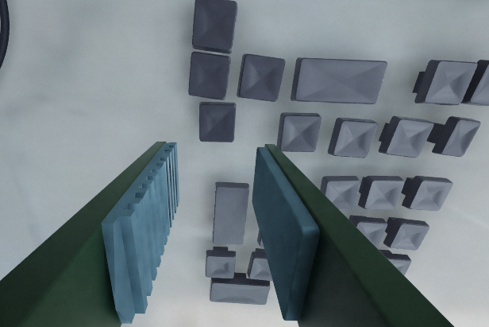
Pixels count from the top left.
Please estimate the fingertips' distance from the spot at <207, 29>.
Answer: 5.3 cm
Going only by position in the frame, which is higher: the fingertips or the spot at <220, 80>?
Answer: the spot at <220, 80>
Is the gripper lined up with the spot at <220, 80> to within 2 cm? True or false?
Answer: false
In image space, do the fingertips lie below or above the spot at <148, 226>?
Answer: above
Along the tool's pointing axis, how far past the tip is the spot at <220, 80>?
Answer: 1.8 cm
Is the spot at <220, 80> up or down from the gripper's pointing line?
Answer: up
